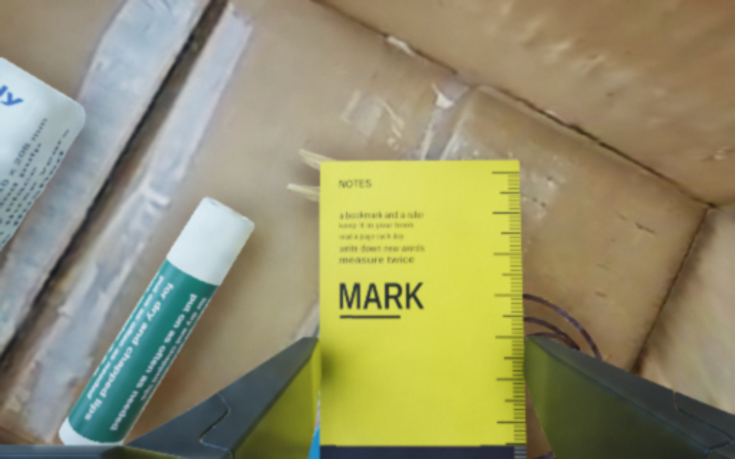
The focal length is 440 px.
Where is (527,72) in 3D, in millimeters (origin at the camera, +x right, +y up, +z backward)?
(45, 44, -124)

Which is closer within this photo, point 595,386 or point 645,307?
point 595,386

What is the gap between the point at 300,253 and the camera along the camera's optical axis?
13.7 cm

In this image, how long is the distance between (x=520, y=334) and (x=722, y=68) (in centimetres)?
7.1

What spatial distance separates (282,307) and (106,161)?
0.07m

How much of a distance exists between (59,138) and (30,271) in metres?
0.04

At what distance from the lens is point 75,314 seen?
134mm

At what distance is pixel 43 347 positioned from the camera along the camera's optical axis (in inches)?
5.24

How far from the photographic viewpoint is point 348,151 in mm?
140

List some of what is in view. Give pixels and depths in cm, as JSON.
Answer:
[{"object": "green lip balm stick", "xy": [135, 344], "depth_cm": 11.5}, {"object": "wooden clothes peg", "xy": [315, 191], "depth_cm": 12.5}]

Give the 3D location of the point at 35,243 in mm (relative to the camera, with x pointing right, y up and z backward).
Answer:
(-101, -4, -135)

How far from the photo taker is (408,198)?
0.11m

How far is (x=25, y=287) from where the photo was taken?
0.440ft

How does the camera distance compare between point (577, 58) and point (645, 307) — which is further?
point (645, 307)

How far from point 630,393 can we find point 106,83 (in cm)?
15.8

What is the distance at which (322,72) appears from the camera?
14.1 centimetres

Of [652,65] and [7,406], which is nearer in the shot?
[652,65]

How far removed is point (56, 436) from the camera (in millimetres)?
132
